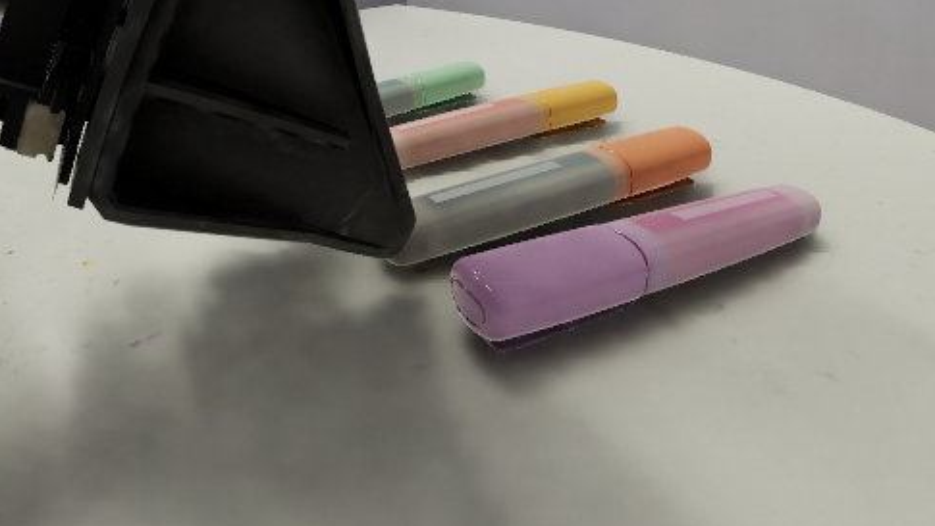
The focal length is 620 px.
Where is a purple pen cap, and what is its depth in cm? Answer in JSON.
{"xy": [560, 276], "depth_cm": 12.4}
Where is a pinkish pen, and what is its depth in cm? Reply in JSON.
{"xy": [471, 124], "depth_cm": 22.8}
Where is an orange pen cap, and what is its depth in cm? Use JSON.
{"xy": [650, 160], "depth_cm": 17.9}
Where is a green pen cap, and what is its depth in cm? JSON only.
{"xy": [436, 87], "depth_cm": 28.9}
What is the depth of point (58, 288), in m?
0.17
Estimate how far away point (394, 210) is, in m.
0.15
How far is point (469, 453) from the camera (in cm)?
10.7
